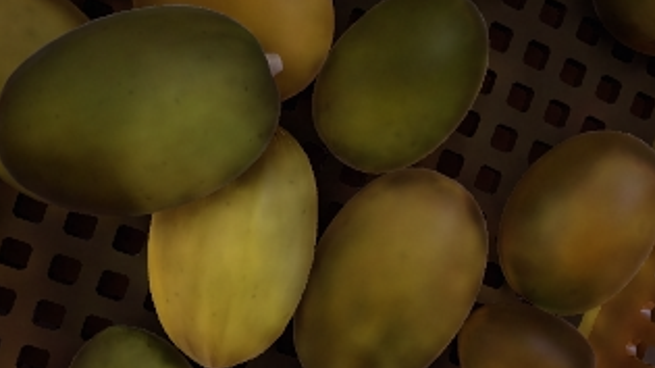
Not the length, the width: how wide is the mango at <552, 221> (meters)? -> 0.059
